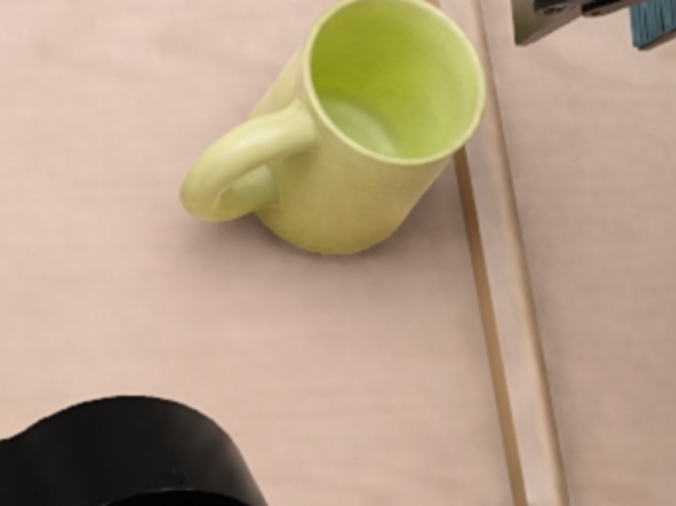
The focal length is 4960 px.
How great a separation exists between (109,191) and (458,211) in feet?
0.50

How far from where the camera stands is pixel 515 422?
203.9cm

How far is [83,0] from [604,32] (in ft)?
0.77

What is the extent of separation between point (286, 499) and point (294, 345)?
0.07 meters

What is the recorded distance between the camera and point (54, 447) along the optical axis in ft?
4.33

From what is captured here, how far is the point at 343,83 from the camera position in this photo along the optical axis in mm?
2072

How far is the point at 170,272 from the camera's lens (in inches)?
79.92

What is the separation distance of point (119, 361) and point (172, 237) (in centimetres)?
6.3

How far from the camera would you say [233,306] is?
2.03m

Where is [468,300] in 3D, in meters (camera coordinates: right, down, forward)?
(0.054, 0.020, 2.072)

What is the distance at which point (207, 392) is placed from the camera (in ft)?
6.60

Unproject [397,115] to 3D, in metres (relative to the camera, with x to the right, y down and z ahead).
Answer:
(0.025, -0.058, 2.072)

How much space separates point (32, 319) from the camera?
2000mm

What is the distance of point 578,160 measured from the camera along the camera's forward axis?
2118 millimetres
